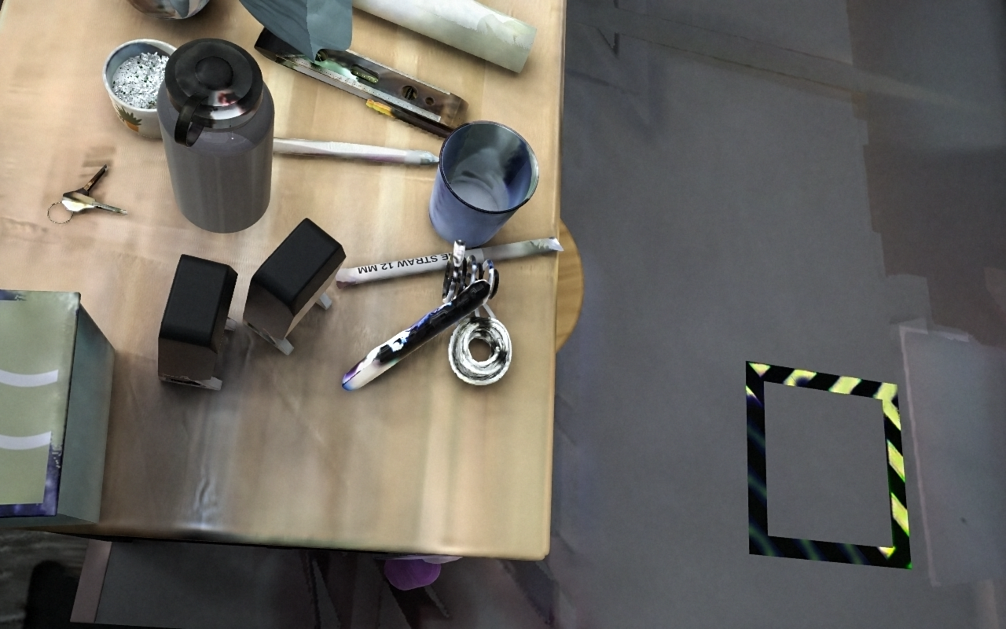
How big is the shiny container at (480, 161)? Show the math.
Physical size ≈ 13.4 cm
Edge pixels: (432, 225), (520, 135)
Size in pixels = √((520 - 432)² + (225 - 135)²) = 126 px
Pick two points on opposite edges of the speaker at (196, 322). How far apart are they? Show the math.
Physical size ≈ 4.7 cm
Edge pixels: (163, 314), (223, 329)
Size in pixels = √((223 - 163)² + (329 - 314)²) = 62 px
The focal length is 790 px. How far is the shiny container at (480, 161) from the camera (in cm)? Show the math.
Depth = focal length × physical size / size in pixels = 790 × 13.4 / 126 = 84.0 cm
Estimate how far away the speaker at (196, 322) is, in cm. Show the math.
Depth = focal length × physical size / size in pixels = 790 × 4.7 / 62 = 59.9 cm
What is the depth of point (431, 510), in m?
0.76
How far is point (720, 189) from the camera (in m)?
2.19
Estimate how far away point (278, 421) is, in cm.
74.5
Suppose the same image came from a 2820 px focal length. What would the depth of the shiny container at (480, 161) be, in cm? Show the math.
Depth = focal length × physical size / size in pixels = 2820 × 13.4 / 126 = 299.9 cm
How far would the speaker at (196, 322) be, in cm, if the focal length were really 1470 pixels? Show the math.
Depth = focal length × physical size / size in pixels = 1470 × 4.7 / 62 = 111.4 cm
